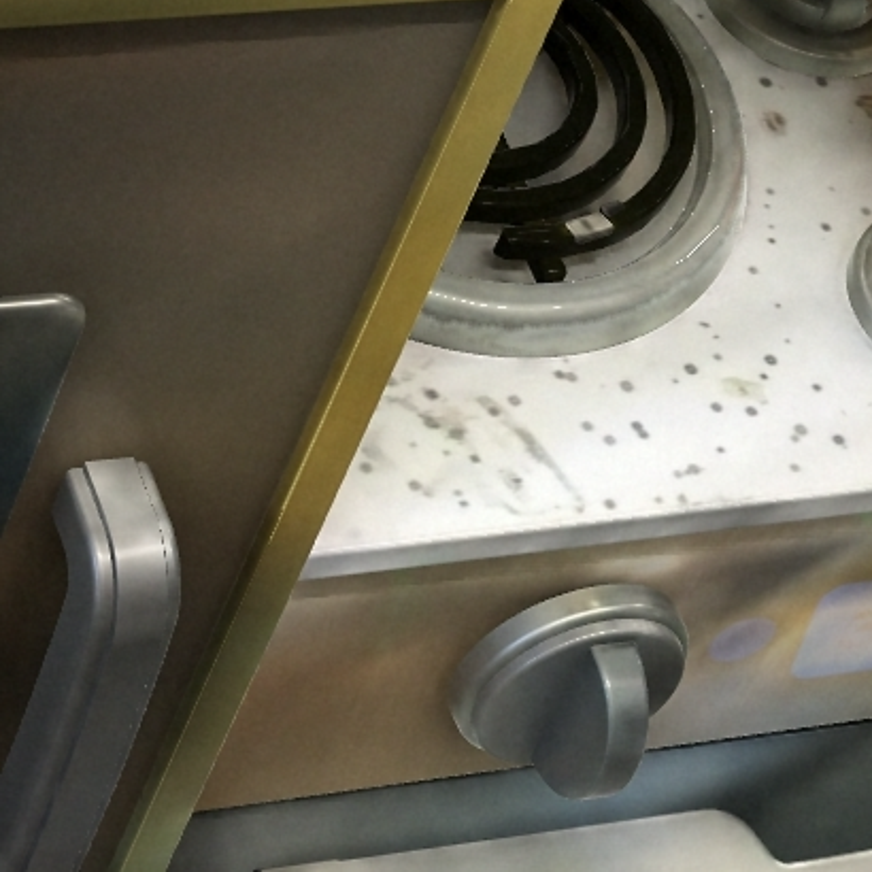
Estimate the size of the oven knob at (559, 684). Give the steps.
True size ≈ 3.3 cm
Opposite edges: (512, 661), (648, 728)
Apparent size = √((648 − 512)² + (728 − 661)²) = 152 px
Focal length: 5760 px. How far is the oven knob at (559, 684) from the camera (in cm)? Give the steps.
Distance from the camera = focal length × true size ÷ apparent size = 5760 × 3.3 ÷ 152 = 125.1 cm
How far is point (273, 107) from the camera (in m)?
1.058
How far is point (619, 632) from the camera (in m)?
1.238
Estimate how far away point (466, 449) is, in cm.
121.6
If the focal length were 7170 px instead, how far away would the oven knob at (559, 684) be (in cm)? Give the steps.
Distance from the camera = focal length × true size ÷ apparent size = 7170 × 3.3 ÷ 152 = 155.7 cm
